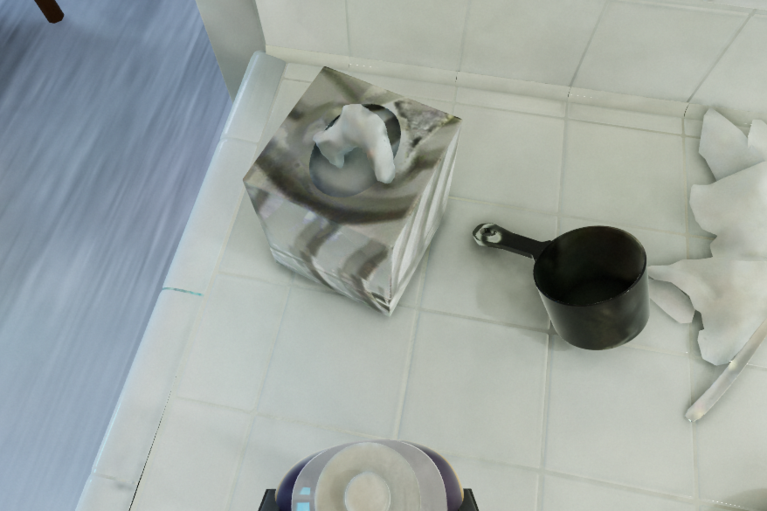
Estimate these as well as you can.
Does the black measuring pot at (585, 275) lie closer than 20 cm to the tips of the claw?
no
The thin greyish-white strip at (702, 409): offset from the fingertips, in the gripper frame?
right: 25.2 cm; down: 3.7 cm; forward: 21.2 cm
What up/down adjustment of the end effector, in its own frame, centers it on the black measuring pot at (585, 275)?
up: 6.0 cm
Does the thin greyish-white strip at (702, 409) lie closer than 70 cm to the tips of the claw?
yes
